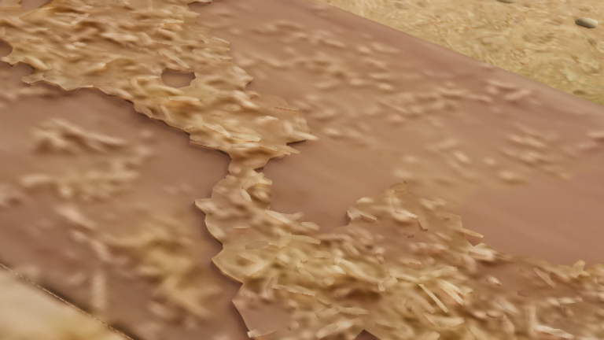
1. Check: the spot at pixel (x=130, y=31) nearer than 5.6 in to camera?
No
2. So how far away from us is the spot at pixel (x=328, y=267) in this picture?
About 8.5 in
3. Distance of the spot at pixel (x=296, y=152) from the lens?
About 9.9 in
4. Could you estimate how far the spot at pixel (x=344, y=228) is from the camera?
About 9.1 in
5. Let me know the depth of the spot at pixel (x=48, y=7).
About 11.7 in
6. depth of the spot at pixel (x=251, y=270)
About 8.5 in
